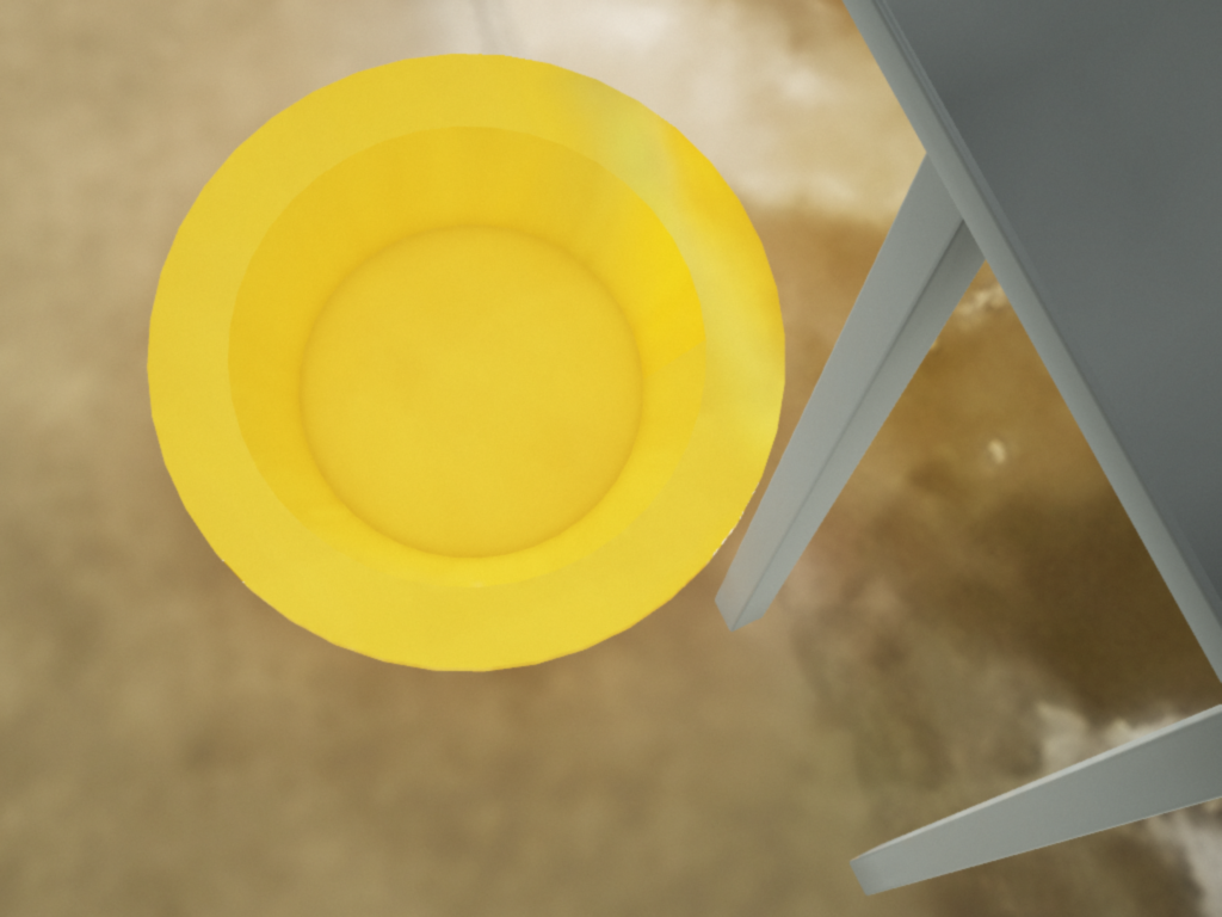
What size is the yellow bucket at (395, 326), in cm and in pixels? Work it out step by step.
True size ≈ 39.9 cm
Opposite edges: (147, 362), (784, 362)
Size in the image = 784 − 147 = 637 px
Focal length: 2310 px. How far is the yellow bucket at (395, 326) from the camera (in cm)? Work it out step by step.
Depth = focal length × true size / size in the image = 2310 × 39.9 / 637 = 144.7 cm
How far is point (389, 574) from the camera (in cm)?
141.8
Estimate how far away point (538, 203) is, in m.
1.538
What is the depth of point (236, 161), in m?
1.475
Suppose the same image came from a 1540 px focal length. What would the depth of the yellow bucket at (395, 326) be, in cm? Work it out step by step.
Depth = focal length × true size / size in the image = 1540 × 39.9 / 637 = 96.5 cm
